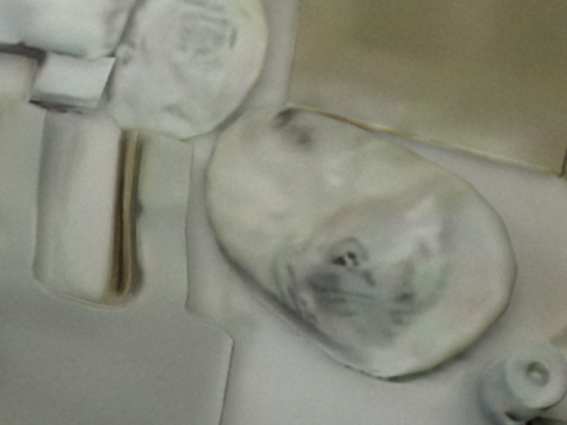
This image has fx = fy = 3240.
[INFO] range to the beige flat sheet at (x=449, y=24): 4.9 metres.
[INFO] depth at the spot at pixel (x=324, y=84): 4.8 metres.
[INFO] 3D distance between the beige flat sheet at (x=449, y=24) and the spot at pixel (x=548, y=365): 0.6 metres.
